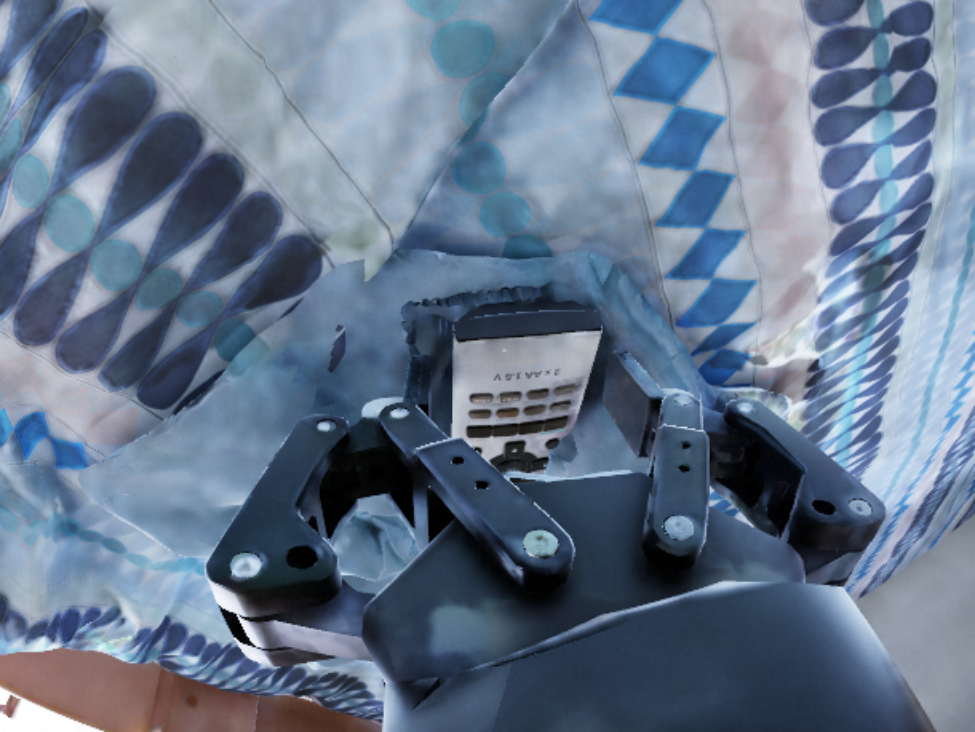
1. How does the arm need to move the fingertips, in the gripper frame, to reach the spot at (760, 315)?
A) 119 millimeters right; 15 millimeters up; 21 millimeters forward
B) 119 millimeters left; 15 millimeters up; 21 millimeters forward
A
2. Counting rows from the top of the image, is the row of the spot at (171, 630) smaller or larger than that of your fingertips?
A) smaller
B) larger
B
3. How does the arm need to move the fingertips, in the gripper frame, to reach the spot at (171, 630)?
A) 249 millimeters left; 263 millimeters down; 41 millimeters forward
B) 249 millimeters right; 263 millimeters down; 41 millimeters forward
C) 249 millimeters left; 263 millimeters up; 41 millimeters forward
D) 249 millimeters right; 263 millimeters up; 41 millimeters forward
A
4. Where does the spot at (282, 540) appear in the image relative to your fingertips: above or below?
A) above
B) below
B
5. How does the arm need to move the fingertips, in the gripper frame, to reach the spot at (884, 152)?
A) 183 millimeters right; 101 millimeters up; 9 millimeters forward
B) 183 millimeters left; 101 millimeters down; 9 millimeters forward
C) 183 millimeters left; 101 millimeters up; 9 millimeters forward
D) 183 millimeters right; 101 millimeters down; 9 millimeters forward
A
